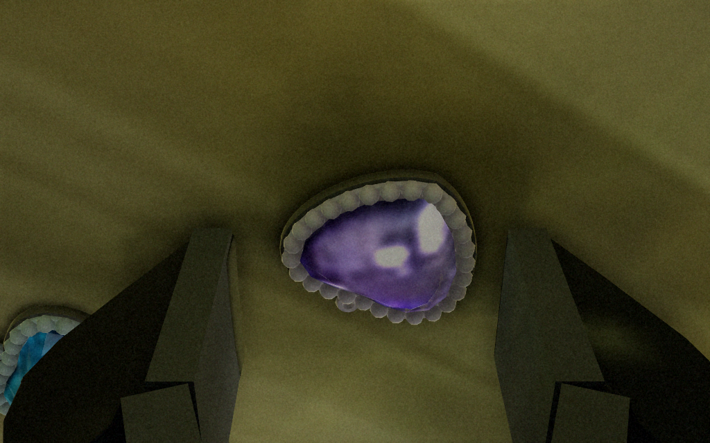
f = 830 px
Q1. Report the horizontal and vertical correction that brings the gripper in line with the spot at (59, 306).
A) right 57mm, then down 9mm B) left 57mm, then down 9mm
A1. B

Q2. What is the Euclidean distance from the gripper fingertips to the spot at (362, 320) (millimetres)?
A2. 16mm.

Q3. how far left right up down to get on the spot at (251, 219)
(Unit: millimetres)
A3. Left 20mm, then up 11mm.

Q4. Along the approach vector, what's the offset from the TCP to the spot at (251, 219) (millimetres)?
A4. 5mm.

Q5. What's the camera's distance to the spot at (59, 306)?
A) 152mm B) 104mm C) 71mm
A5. A

